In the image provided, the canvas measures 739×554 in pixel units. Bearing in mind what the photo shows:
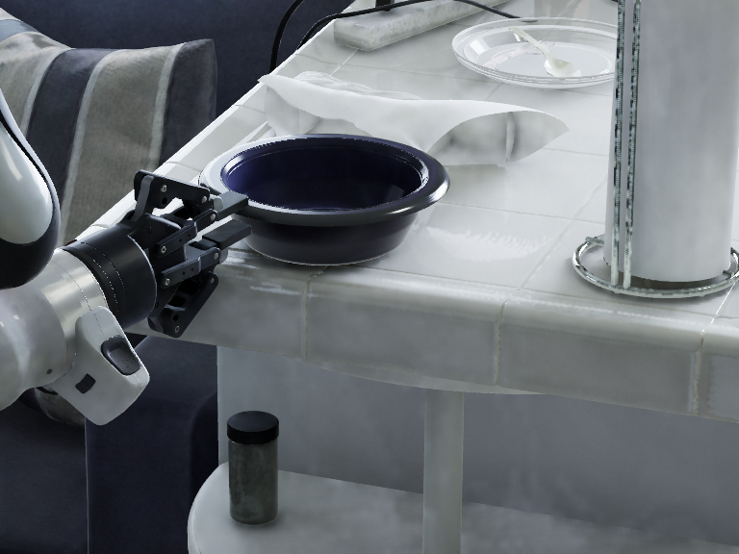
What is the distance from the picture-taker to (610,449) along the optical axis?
256.5cm

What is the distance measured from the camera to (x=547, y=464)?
259.2 centimetres

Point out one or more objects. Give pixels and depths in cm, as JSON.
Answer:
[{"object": "cylindrical container", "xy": [252, 465], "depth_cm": 256.2}, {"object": "metal paper towel holder", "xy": [733, 279], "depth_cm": 226.2}, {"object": "dark bowl", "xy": [305, 179], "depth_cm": 241.1}, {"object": "plastic spoon", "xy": [561, 67], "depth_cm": 272.5}]

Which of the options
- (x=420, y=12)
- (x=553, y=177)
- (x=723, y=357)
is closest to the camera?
(x=723, y=357)

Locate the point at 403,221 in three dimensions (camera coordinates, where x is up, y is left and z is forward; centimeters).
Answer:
(4.3, -2.6, 230.3)

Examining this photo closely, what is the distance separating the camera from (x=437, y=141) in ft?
8.285

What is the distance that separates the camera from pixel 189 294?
7.315 ft

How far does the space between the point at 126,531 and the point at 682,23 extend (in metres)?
0.968

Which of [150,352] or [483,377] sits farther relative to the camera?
[150,352]

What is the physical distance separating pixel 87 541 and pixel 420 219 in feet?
2.409

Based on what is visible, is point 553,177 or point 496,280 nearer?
point 496,280

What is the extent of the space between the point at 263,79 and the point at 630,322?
0.543 meters

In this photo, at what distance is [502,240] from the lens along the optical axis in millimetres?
2351

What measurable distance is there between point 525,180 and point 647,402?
0.337m

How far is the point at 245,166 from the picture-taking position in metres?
2.378

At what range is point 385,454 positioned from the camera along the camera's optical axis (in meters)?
2.645

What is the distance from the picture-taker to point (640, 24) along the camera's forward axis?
7.095 ft

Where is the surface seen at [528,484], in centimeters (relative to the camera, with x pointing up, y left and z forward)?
(-18.2, -14.0, 260.6)
